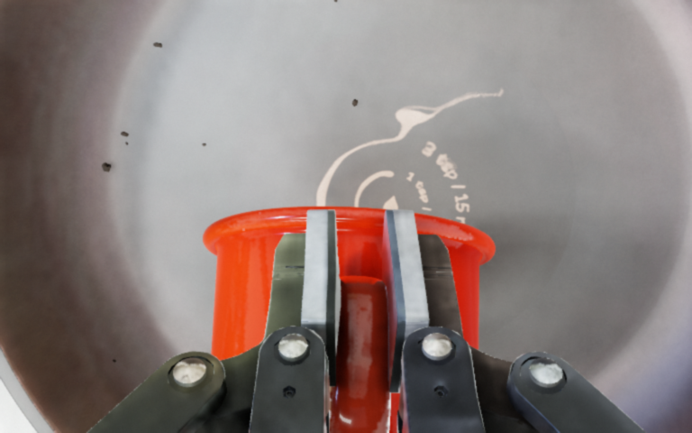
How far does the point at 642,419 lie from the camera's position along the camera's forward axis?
282 millimetres

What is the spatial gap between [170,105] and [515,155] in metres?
0.137

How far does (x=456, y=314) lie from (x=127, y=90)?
18.5 centimetres

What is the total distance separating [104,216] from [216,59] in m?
0.082

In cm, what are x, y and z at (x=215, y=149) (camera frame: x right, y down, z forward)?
(-5.3, -2.7, 27.5)

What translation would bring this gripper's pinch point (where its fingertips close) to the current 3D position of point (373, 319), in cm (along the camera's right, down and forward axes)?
(0.3, 1.6, -1.7)

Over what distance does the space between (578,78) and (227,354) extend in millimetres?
163

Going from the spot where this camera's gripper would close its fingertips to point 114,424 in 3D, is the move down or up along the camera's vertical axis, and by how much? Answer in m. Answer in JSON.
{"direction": "down", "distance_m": 0.028}

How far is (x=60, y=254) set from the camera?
0.910ft

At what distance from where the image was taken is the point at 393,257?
0.144 meters

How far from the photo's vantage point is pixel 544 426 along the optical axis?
11.3 cm

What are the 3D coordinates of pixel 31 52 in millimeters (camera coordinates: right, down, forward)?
(-111, -57, 239)

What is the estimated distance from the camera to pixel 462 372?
0.390 ft

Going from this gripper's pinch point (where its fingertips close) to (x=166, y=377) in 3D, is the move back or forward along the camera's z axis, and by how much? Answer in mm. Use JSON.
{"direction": "back", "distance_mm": 47}

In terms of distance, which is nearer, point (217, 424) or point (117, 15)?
point (217, 424)

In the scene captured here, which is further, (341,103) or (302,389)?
(341,103)

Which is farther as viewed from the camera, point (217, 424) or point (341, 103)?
point (341, 103)

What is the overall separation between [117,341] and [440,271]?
7.61 inches

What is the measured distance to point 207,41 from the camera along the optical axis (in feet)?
0.857

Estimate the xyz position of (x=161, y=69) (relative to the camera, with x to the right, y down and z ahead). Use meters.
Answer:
(-0.072, -0.058, 0.266)

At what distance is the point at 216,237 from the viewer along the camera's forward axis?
19.8 centimetres

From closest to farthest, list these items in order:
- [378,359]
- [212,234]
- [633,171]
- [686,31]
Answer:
[378,359]
[212,234]
[686,31]
[633,171]

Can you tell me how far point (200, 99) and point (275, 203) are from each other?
0.051 m

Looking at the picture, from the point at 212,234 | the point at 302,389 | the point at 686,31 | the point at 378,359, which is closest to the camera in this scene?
the point at 302,389

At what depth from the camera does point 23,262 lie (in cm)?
26.3

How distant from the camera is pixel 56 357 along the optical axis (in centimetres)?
27.1

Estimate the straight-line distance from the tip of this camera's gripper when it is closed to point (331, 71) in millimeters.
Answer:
114
